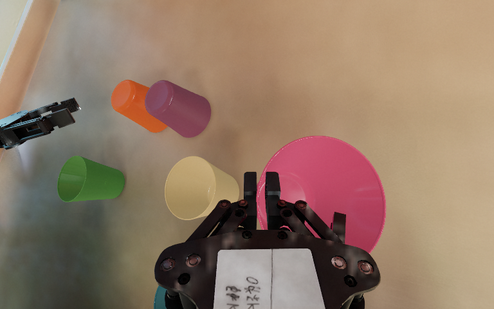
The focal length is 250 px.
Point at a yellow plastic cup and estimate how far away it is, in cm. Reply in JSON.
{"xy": [201, 194], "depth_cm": 38.6}
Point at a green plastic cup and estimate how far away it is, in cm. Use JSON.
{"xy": [97, 179], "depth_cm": 43.2}
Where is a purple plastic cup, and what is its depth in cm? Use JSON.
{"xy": [194, 111], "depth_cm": 40.4}
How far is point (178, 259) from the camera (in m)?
0.105
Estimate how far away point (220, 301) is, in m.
0.091
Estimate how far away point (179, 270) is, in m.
0.101
